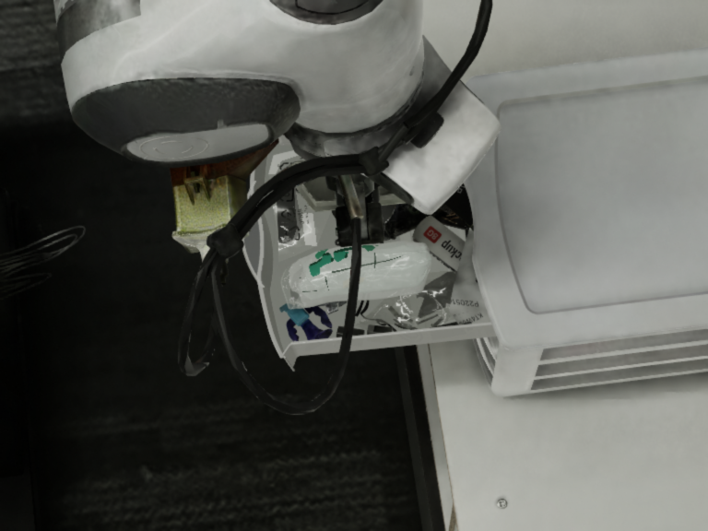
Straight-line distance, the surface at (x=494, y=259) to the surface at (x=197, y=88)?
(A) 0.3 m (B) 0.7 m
(A) 0.3 m

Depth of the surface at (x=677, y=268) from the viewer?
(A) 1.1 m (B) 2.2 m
(A) 1.1 m

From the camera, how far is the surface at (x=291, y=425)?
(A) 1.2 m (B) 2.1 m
(B) 2.1 m

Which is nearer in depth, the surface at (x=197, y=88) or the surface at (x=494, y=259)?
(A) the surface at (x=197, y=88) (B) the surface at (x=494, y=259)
(A) the surface at (x=197, y=88)

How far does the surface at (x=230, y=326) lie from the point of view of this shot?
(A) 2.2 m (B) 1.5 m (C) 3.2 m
(A) 2.2 m

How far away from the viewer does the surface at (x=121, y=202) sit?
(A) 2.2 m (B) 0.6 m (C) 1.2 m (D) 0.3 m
(A) 2.2 m

